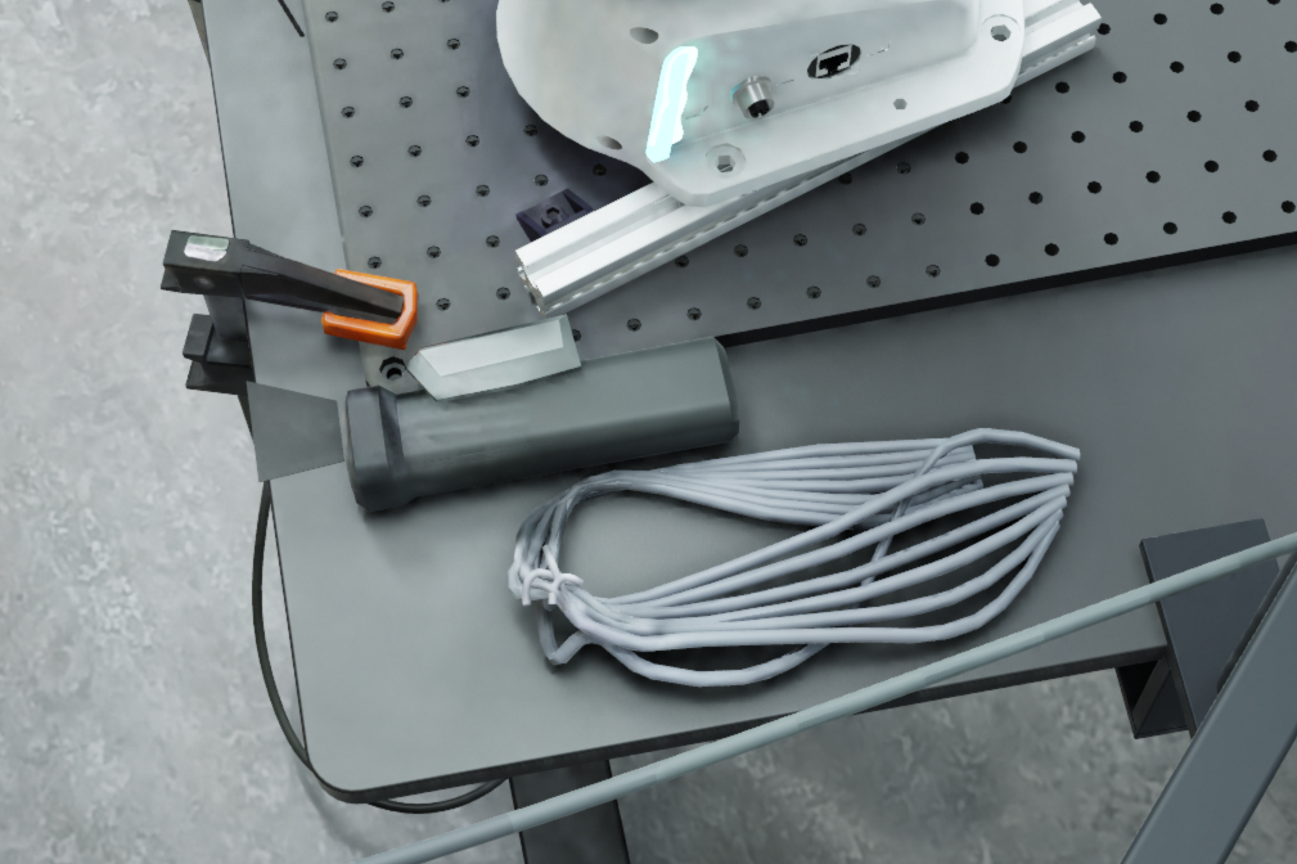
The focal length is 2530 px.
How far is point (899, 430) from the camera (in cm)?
104.5
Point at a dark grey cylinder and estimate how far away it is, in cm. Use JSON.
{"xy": [499, 401], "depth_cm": 102.1}
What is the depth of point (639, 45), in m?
0.988
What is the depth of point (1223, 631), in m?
0.996
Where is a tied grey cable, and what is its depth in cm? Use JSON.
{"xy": [910, 469], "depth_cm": 102.7}
